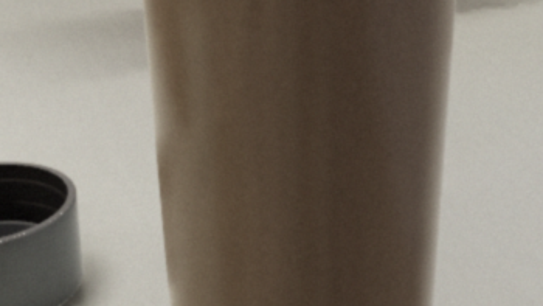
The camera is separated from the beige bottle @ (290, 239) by 0.165 m.
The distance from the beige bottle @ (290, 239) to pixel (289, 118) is 0.023 m.
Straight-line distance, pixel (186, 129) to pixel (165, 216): 0.026 m.
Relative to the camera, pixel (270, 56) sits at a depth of 0.151 m.
